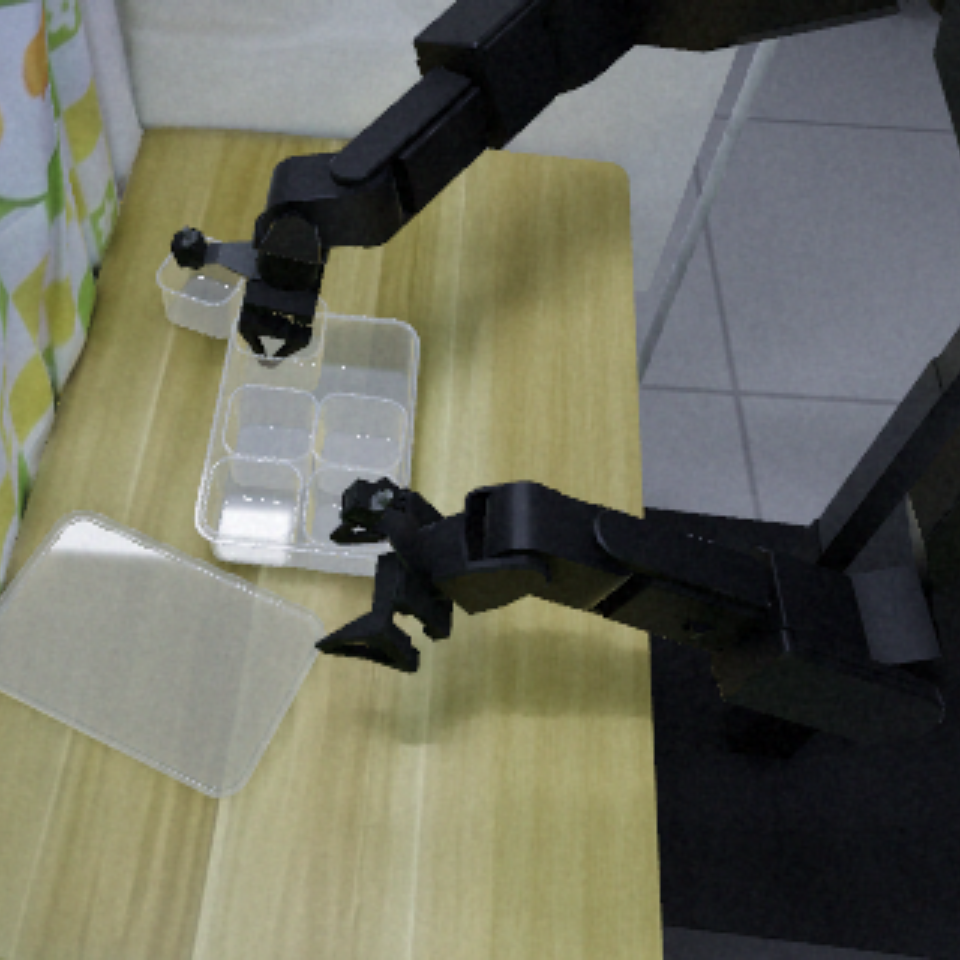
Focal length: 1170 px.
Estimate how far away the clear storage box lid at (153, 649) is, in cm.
109.7
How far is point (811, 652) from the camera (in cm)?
84.7
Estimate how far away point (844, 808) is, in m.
1.500
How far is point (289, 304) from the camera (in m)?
1.049
